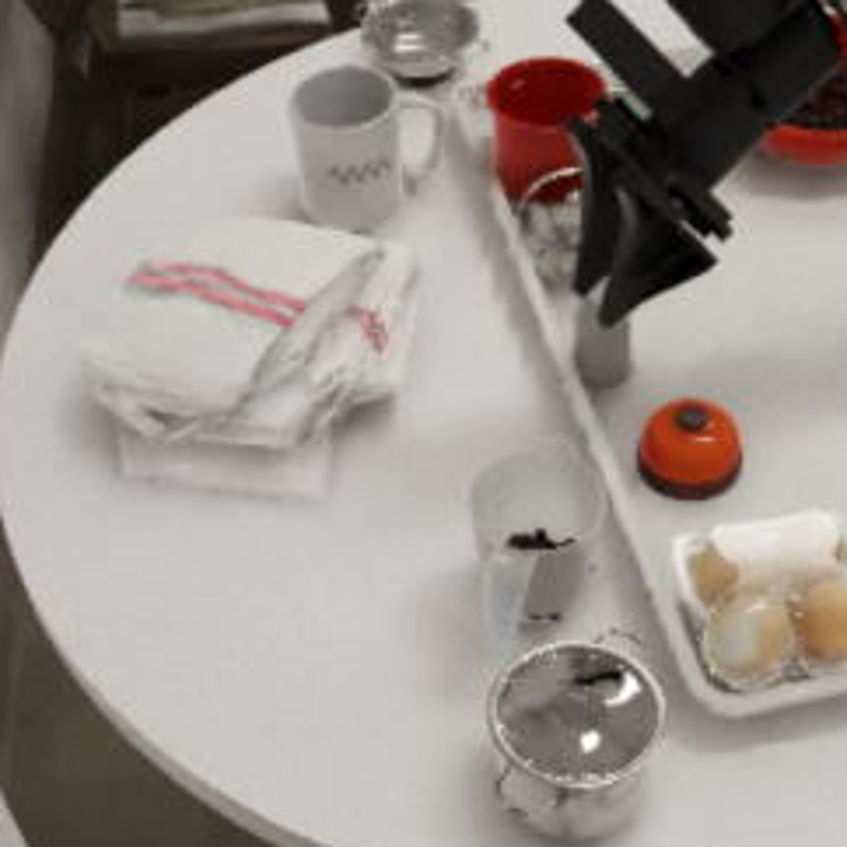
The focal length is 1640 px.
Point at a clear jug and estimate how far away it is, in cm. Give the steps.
Pixel: (512, 495)
Edges: (479, 556), (597, 543)
Size in pixels = √((597 - 479)² + (556 - 543)²) = 119 px
Physical size ≈ 7.1 cm
Distance from the camera = focal length × physical size / size in pixels = 1640 × 7.1 / 119 = 97.8 cm
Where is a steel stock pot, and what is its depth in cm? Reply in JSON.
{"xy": [593, 806], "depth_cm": 90.0}
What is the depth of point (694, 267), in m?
0.992
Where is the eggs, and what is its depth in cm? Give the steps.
Pixel: (782, 554)
Edges: (769, 518), (796, 681)
Size in pixels = √((796 - 769)² + (681 - 518)²) = 165 px
Physical size ≈ 9.8 cm
Distance from the camera = focal length × physical size / size in pixels = 1640 × 9.8 / 165 = 97.4 cm
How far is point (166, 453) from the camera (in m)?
1.130
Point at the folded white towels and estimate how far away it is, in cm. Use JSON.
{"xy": [295, 456], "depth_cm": 111.6}
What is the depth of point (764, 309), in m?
1.186
